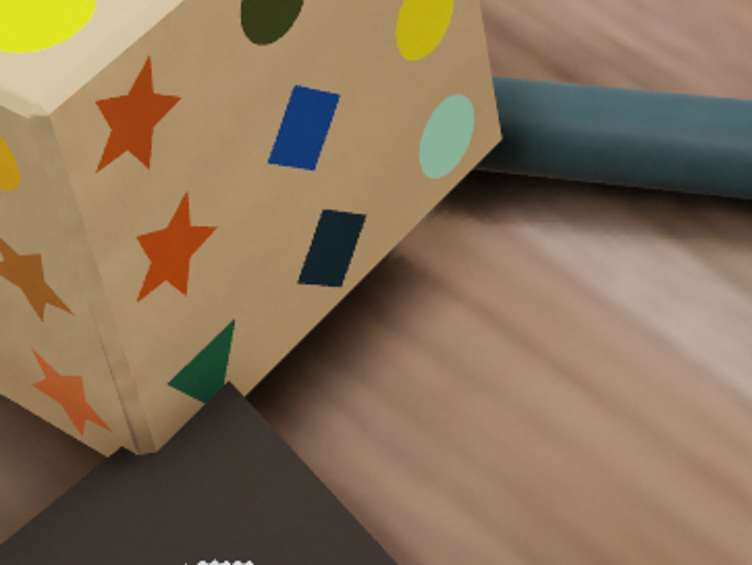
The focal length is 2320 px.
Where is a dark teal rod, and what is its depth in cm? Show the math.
Location: (534, 127)
Edge pixels: (666, 190), (676, 93)
Size in pixels = √((676 − 666)² + (190 − 93)²) = 98 px
True size ≈ 1.2 cm
Depth = focal length × true size ÷ size in pixels = 2320 × 1.2 ÷ 98 = 28.4 cm
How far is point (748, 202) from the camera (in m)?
0.277
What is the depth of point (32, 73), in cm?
21.3
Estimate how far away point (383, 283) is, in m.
0.279
